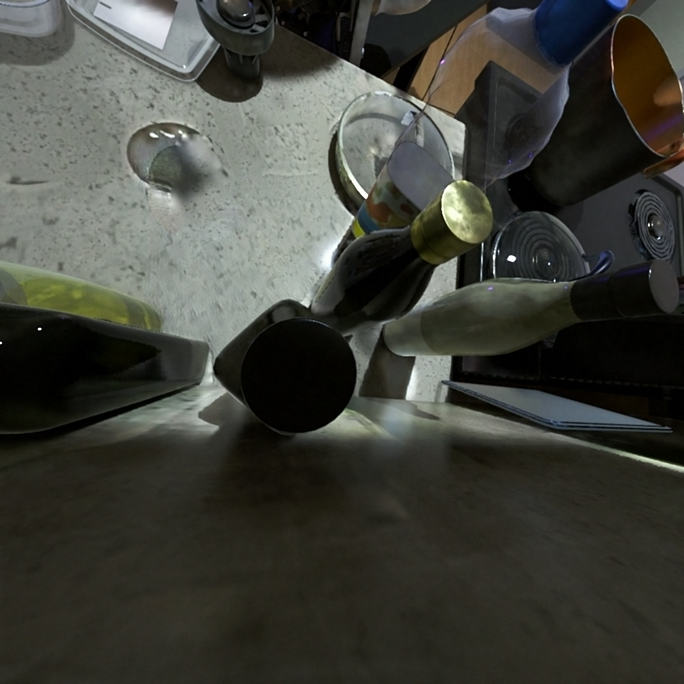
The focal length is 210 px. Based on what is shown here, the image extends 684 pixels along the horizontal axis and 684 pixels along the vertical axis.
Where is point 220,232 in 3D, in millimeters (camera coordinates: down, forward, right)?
(-159, 310, -176)

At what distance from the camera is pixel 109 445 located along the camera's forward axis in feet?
0.34

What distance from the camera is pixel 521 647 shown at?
0.04 m

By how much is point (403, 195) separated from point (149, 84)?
38.8 cm

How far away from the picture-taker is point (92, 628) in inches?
1.51

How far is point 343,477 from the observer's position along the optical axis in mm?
98

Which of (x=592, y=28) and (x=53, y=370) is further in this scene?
(x=592, y=28)

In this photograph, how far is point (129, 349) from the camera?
13.6 centimetres

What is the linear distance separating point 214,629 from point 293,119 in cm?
52.8

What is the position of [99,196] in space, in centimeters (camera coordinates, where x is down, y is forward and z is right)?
(-18.5, 27.2, -30.8)

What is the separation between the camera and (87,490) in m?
0.07

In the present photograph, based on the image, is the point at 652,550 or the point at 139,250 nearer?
the point at 652,550

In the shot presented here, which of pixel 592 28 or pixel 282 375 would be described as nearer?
pixel 282 375

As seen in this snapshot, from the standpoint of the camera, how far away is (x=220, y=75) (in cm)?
32.5

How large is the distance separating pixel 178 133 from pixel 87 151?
10.9 centimetres

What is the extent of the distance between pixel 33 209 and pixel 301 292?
0.32 meters

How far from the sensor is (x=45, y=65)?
0.27 meters
